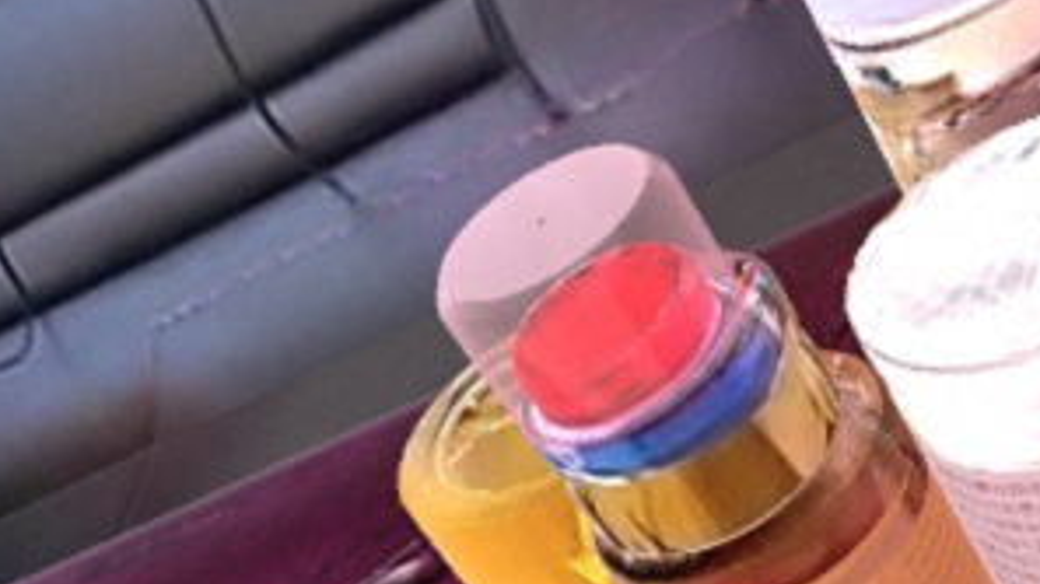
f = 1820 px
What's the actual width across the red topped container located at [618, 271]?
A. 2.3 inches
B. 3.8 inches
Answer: A. 2.3 inches
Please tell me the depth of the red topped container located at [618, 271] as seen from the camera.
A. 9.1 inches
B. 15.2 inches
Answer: B. 15.2 inches
